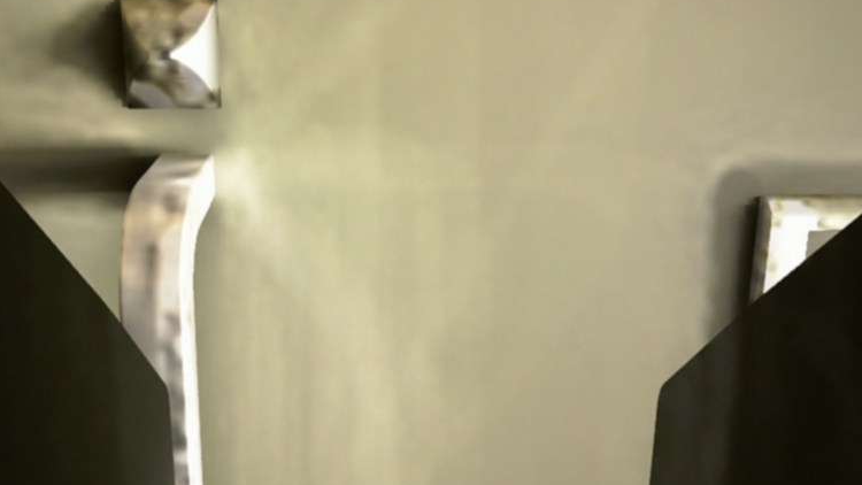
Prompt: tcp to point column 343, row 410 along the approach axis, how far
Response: Projected onto the approach axis, the distance from the fingertips to point column 343, row 410 comes to 6.6 cm.

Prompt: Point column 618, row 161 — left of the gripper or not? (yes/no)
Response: no

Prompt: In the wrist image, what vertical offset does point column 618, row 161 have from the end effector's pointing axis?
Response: In the gripper frame, the vertical correction needed to align with point column 618, row 161 is 1.1 cm up.

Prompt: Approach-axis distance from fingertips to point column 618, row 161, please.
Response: Counting only the direction the gripper points, point column 618, row 161 is ahead of the jaw tips by 6.8 cm.

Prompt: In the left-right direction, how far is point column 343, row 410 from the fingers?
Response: To line the gripper up with point column 343, row 410, it needs to move 0.8 cm left.

